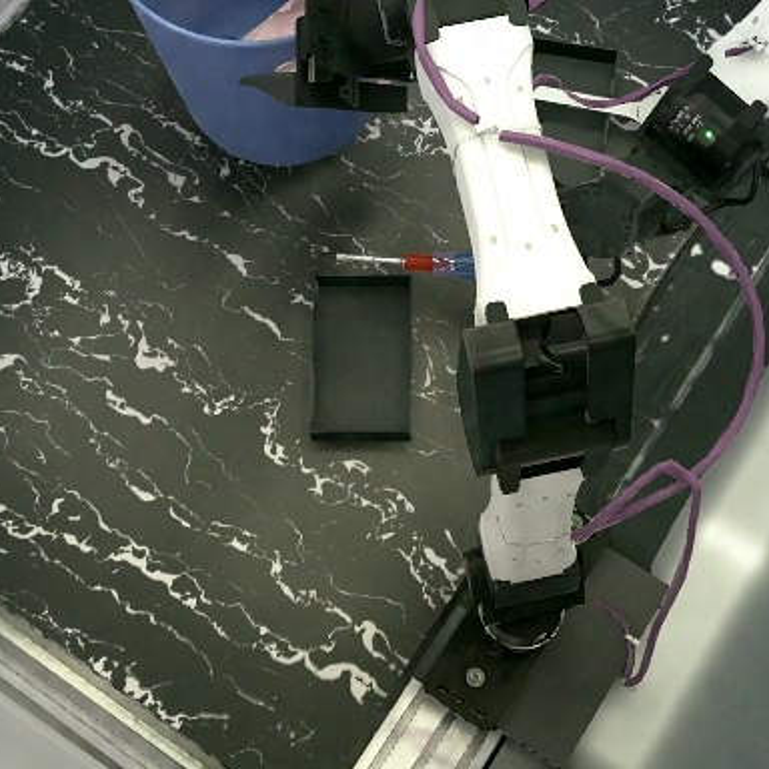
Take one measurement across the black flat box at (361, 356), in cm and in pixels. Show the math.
Real size: about 9.2 cm
Edges: (312, 356), (412, 358)
Size in pixels = sqrt((412 - 312)^2 + (358 - 356)^2) = 100 px
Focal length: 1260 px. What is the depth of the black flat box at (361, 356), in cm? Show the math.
Depth = focal length * real size / size in pixels = 1260 * 9.2 / 100 = 115.9 cm
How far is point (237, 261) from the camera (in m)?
1.200
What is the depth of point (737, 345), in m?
1.162
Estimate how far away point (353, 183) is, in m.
1.225
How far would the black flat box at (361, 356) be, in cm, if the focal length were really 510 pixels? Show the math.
Depth = focal length * real size / size in pixels = 510 * 9.2 / 100 = 46.9 cm
